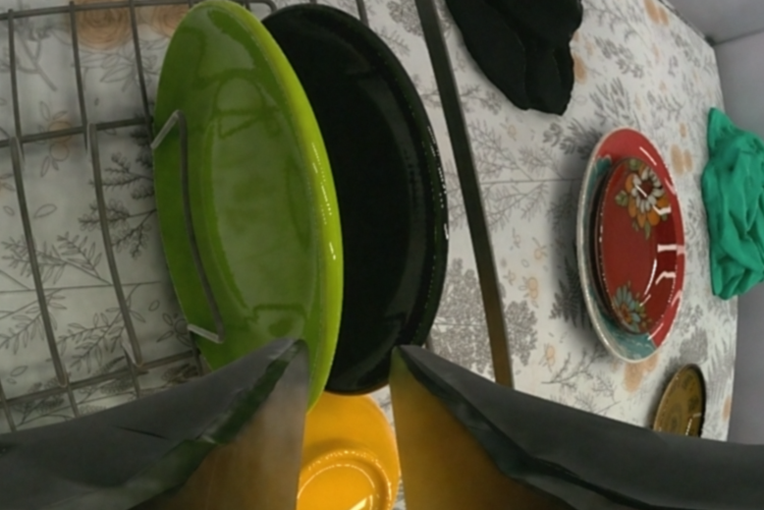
Left or right of the gripper: the dark red floral plate at [629, 187]? Answer in a sentence.
Answer: Aligning the TCP with the dark red floral plate at [629, 187] requires a shift to the right.
Does the TCP fall short of the dark red floral plate at [629, 187] after 0.8 metres along its heading? Answer yes or no.
Answer: no
Still short of point [105, 162] after the jaws advance 0.3 metres straight ahead? Answer yes or no.
Answer: no
